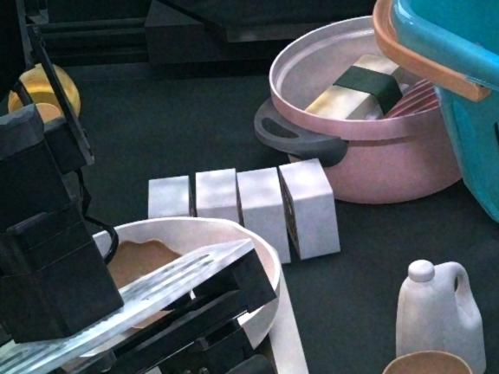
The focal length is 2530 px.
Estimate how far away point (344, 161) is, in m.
1.305
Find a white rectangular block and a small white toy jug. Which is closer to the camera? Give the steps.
White rectangular block: at (301, 214), depth: about 127.1 cm
Small white toy jug: at (454, 319), depth: about 115.4 cm
Comparison: 115.4 < 127.1
Answer: small white toy jug
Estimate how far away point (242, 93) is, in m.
1.441
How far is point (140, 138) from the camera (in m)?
1.409
